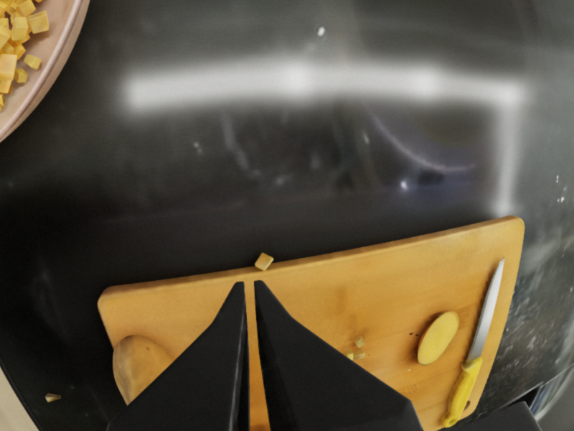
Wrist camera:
| Distance (the knife at (465, 379), the spot at pixel (138, 352)) | 11.0 in. |
| the spot at pixel (438, 67) depth | 7.5 in. |
| which nearer the spot at pixel (271, 75) vs the knife at (465, 379) | The spot at pixel (271, 75). |
| depth reading for the spot at pixel (318, 75) | 6.9 in. |
| depth reading for the spot at pixel (82, 31) | 5.4 in. |
| the spot at pixel (429, 220) distance to camera | 8.5 in. |
| spatial distance the spot at pixel (318, 75) to the spot at pixel (271, 75) | 1.1 in. |
| the spot at pixel (138, 352) depth estimate | 6.7 in. |
